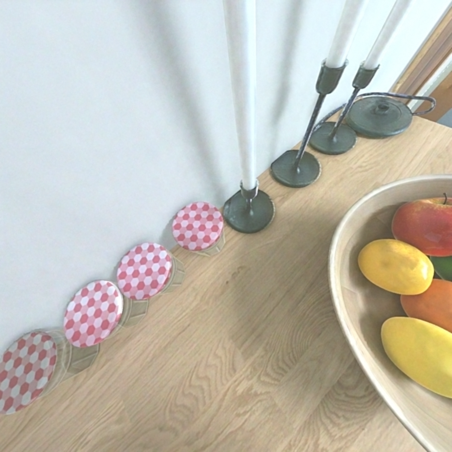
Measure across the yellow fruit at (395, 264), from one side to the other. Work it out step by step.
Physical size ≈ 6.9 cm
Edges: (386, 289), (405, 242)
Size in pixels = √((405 − 386)² + (289 − 242)²) = 51 px
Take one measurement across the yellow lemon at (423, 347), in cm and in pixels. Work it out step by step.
Physical size ≈ 6.5 cm
Edges: (409, 376), (435, 325)
Size in pixels = √((435 − 409)² + (376 − 325)²) = 57 px
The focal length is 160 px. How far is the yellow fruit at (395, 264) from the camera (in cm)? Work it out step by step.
Depth = focal length × physical size / size in pixels = 160 × 6.9 / 51 = 21.6 cm
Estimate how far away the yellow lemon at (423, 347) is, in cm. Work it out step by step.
Depth = focal length × physical size / size in pixels = 160 × 6.5 / 57 = 18.2 cm
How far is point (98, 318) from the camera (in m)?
0.231
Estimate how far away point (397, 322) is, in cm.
20.1
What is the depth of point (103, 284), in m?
0.249
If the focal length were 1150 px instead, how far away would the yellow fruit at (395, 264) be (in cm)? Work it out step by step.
Depth = focal length × physical size / size in pixels = 1150 × 6.9 / 51 = 155.6 cm
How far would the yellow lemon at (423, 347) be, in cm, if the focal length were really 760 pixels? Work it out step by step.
Depth = focal length × physical size / size in pixels = 760 × 6.5 / 57 = 86.7 cm
